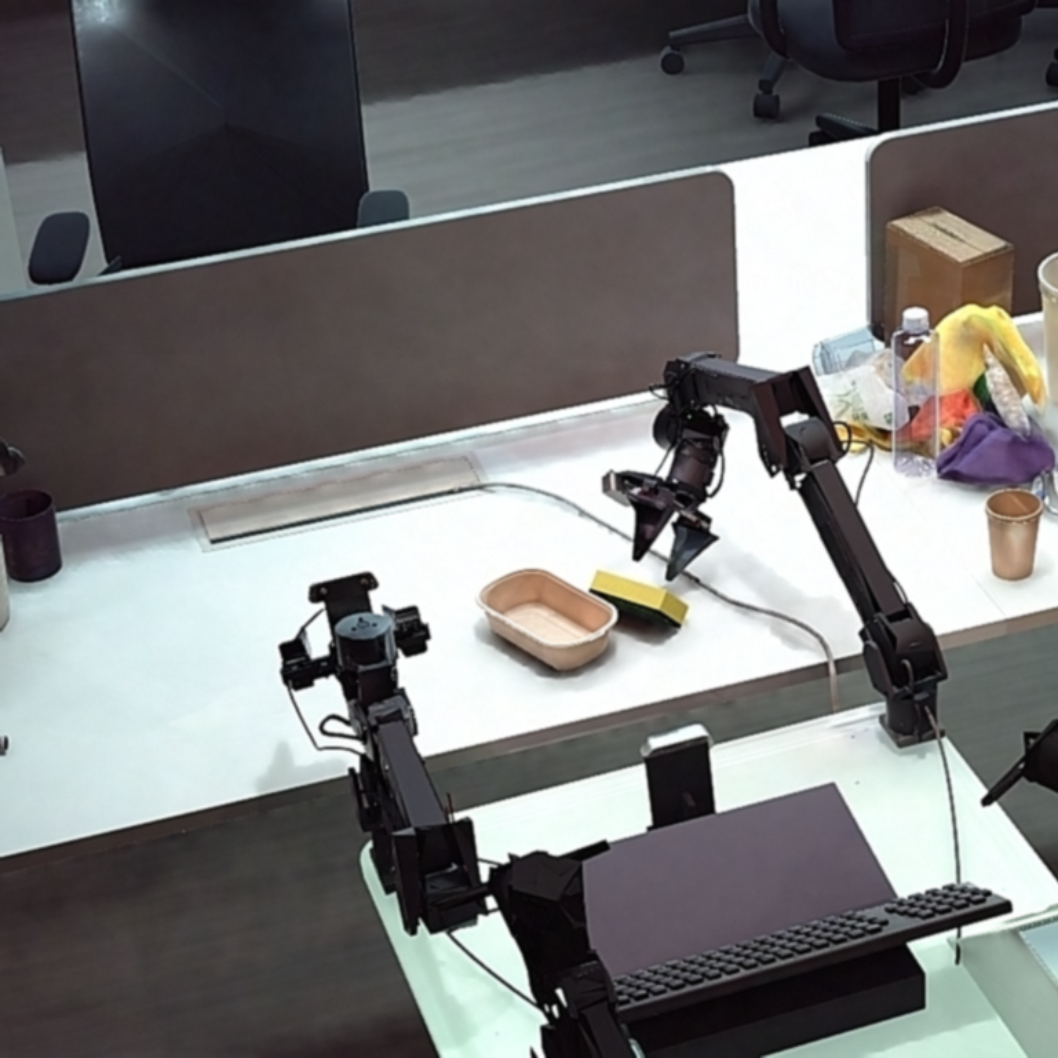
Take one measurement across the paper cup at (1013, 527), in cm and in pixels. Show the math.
Actual size ≈ 11.6 cm
Edges: (1013, 489), (1013, 581)
Size in pixels = 581 - 489 = 92 px
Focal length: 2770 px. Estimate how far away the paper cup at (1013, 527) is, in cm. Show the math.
Depth = focal length * actual size / size in pixels = 2770 * 11.6 / 92 = 349.3 cm
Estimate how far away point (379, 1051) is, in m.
3.889
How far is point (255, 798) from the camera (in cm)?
316.9
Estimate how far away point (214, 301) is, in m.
3.607
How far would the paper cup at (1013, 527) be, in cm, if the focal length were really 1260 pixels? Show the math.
Depth = focal length * actual size / size in pixels = 1260 * 11.6 / 92 = 158.9 cm
